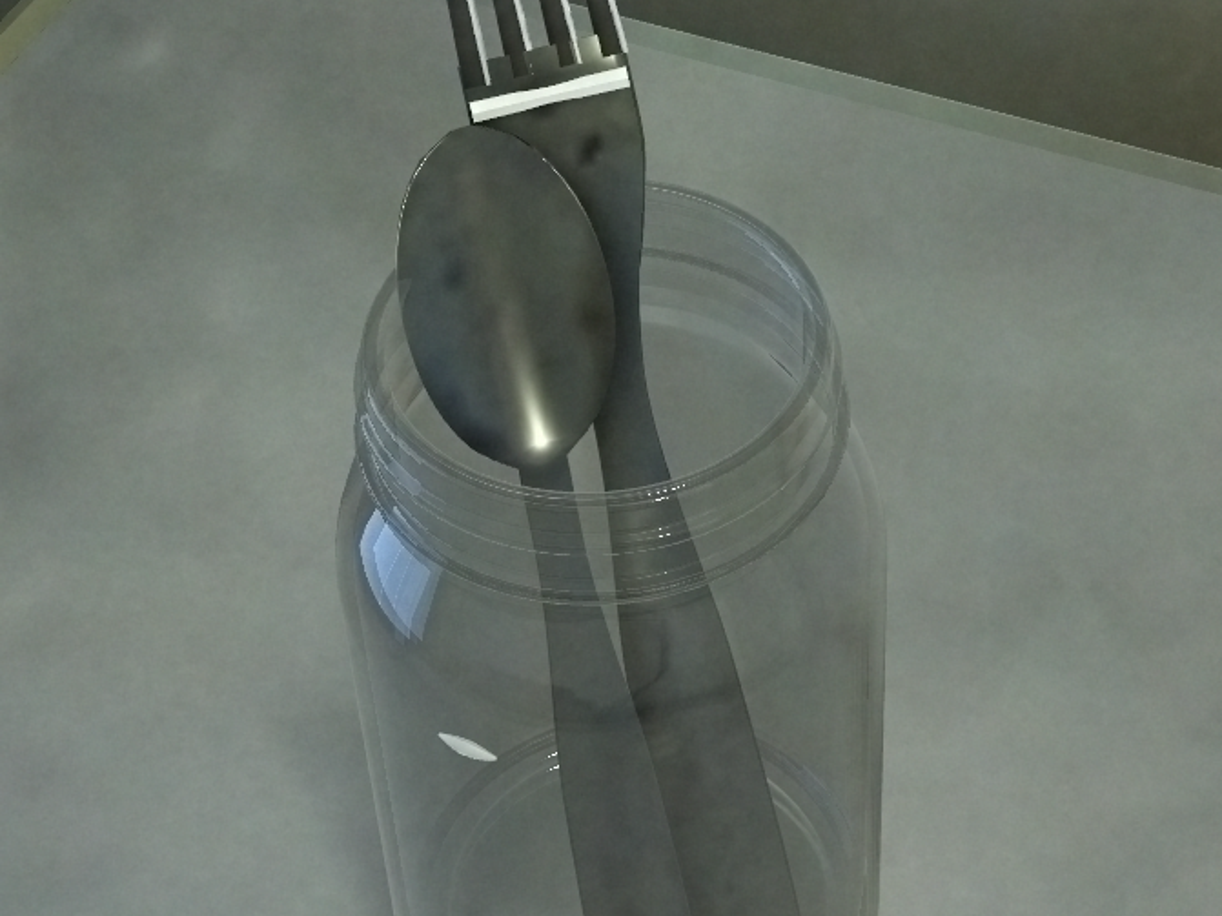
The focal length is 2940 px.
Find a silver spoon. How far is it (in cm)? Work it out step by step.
Pixel: (510, 239)
Endpoints: (402, 323), (611, 296)
Size in the image = sqrt((611 - 402)^2 + (323 - 296)^2) = 211 px
True size: about 3.0 cm
Distance = focal length * true size / size in the image = 2940 * 3.0 / 211 = 41.8 cm
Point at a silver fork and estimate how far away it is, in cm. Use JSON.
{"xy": [596, 142], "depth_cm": 41.3}
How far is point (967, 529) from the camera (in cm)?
55.4
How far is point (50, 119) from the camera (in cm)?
64.9
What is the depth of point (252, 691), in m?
0.530
